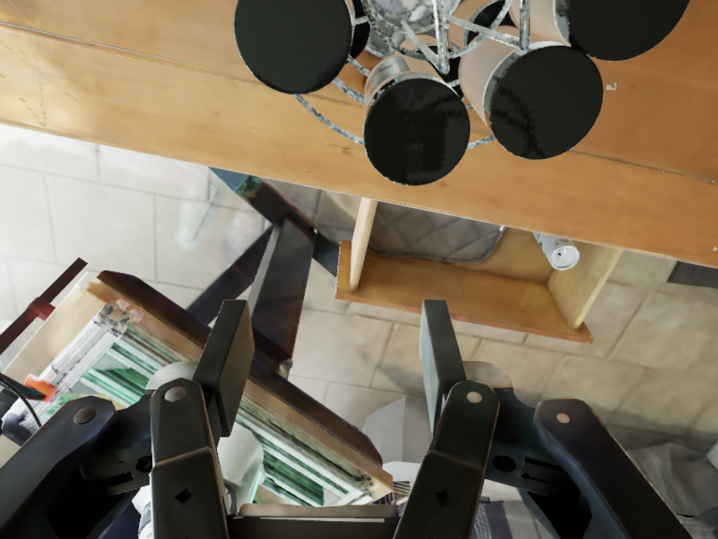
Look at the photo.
depth from camera for the spot at (159, 41)
(a) 20 centimetres
(b) 40 centimetres
(c) 10 centimetres
(d) 79 centimetres
b
How much distance separates the camera from the spot at (499, 489)?
(a) 51 centimetres
(b) 157 centimetres
(c) 89 centimetres
b
What is the Euclidean distance between the spot at (198, 418) and the spot at (717, 189)?
(a) 25 centimetres
(b) 52 centimetres
(c) 109 centimetres
b
